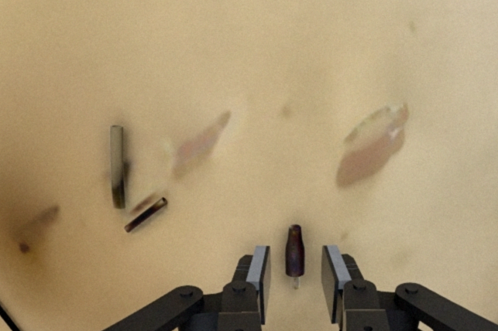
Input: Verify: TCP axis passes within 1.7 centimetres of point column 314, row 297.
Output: no
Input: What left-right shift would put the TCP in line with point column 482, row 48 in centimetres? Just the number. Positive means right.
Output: 11.1
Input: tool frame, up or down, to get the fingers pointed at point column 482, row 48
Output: up
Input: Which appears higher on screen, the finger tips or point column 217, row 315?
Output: the finger tips
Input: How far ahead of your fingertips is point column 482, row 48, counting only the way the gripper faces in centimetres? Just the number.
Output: 2.1
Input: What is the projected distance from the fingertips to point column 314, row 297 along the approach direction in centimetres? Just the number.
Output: 2.4
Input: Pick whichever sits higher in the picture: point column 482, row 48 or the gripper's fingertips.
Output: point column 482, row 48
